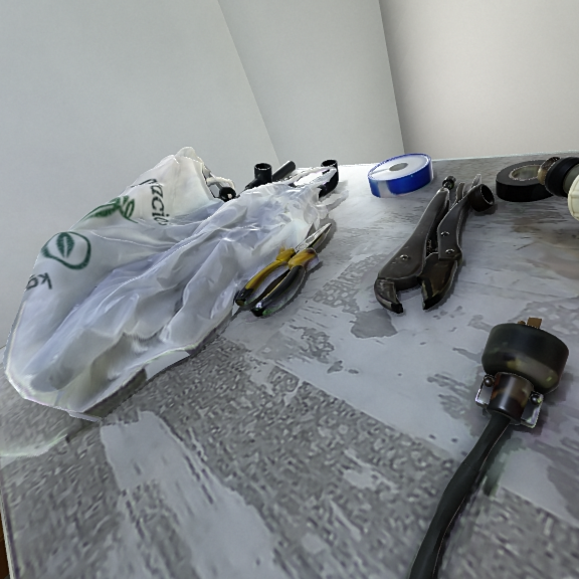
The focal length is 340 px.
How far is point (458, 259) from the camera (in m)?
0.292
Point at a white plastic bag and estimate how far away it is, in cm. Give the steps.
Location: (147, 276)
Edge pixels: (6, 377), (287, 178)
Size in pixels = sqrt((287 - 6)^2 + (377 - 178)^2) = 344 px
True size: about 34.5 cm
Depth = focal length * true size / size in pixels = 340 * 34.5 / 344 = 34.1 cm
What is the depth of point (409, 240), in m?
0.328
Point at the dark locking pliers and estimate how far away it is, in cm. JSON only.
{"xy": [408, 266], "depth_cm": 29.7}
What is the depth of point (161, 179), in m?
0.449
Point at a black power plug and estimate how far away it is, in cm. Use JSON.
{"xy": [522, 360], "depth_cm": 17.2}
